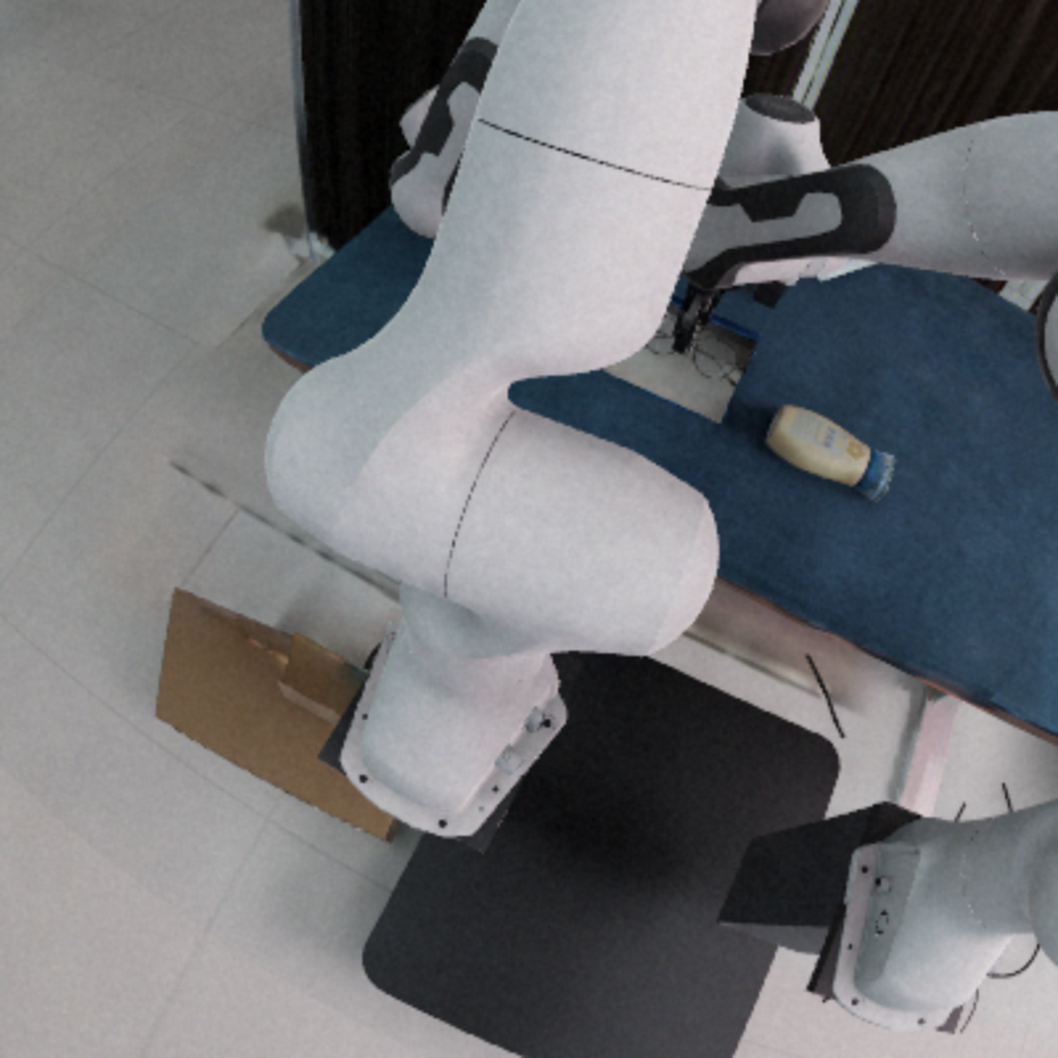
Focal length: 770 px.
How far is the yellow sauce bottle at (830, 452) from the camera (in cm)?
91.2
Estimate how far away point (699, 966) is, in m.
1.08
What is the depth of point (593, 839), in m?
1.16
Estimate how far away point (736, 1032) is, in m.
1.03
